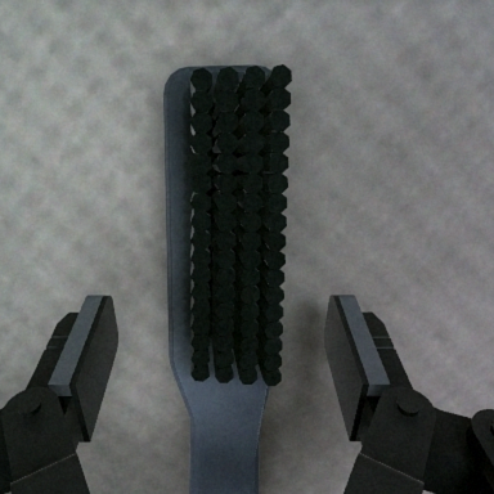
left or right from the jaws to the surface at (286, 8):
right
range to the surface at (315, 257) from gripper tips (cm):
4.1
fingertip plane to the surface at (286, 8) (cm):
4.4
